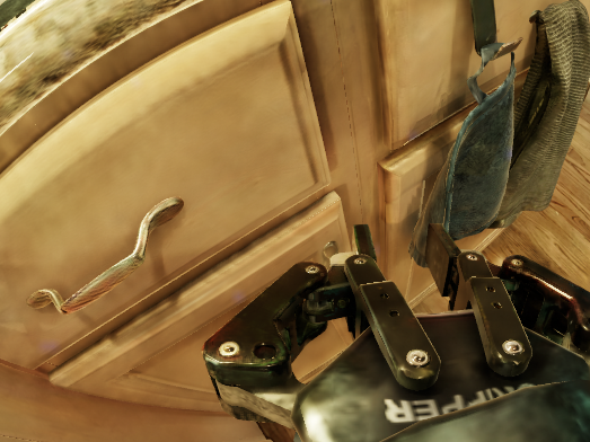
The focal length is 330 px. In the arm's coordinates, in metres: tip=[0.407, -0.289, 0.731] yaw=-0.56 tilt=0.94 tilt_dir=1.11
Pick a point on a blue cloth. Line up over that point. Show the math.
Blue cloth: at (461, 176)
Going straight down, the gripper lands at: (385, 374)
Error right in the picture ≈ 0.080 m
Error up in the picture ≈ 0.116 m
Picture right, in the arm's axes = (cos(yaw), sin(yaw)) = (cos(-0.56), sin(-0.56)) = (0.847, -0.531)
Picture up, in the arm's axes = (-sin(yaw), cos(yaw)) = (0.531, 0.847)
Move = error right × picture right + error up × picture up = 0.080 × (0.847, -0.531) + 0.116 × (0.531, 0.847) = (0.129, 0.056) m
Target = tip + move = (0.407, -0.289) + (0.129, 0.056) = (0.536, -0.233) m
Distance to move = √(0.129² + 0.056²) = 0.141 m
Lined up already (within 0.02 m)? 0.141 ≥ 0.02, so no
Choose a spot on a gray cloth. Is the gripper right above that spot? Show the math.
Gray cloth: at (543, 91)
Going straight down, the gripper lands at: (385, 374)
Error right in the picture ≈ 0.192 m
Error up in the picture ≈ 0.190 m
Picture right, in the arm's axes = (cos(yaw), sin(yaw)) = (cos(-0.56), sin(-0.56)) = (0.847, -0.531)
Picture up, in the arm's axes = (-sin(yaw), cos(yaw)) = (0.531, 0.847)
Move = error right × picture right + error up × picture up = 0.192 × (0.847, -0.531) + 0.190 × (0.531, 0.847) = (0.264, 0.059) m
Target = tip + move = (0.407, -0.289) + (0.264, 0.059) = (0.671, -0.230) m
Distance to move = √(0.264² + 0.059²) = 0.271 m
Lined up (within 0.02 m)? 0.271 ≥ 0.02, so no
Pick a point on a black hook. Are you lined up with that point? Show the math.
Black hook: at (482, 32)
Going straight down, the gripper lands at: (385, 374)
Error right in the picture ≈ 0.078 m
Error up in the picture ≈ 0.127 m
Picture right, in the arm's axes = (cos(yaw), sin(yaw)) = (cos(-0.56), sin(-0.56)) = (0.847, -0.531)
Picture up, in the arm's axes = (-sin(yaw), cos(yaw)) = (0.531, 0.847)
Move = error right × picture right + error up × picture up = 0.078 × (0.847, -0.531) + 0.127 × (0.531, 0.847) = (0.134, 0.066) m
Target = tip + move = (0.407, -0.289) + (0.134, 0.066) = (0.541, -0.223) m
Distance to move = √(0.134² + 0.066²) = 0.149 m
Lined up (within 0.02 m)? 0.149 ≥ 0.02, so no
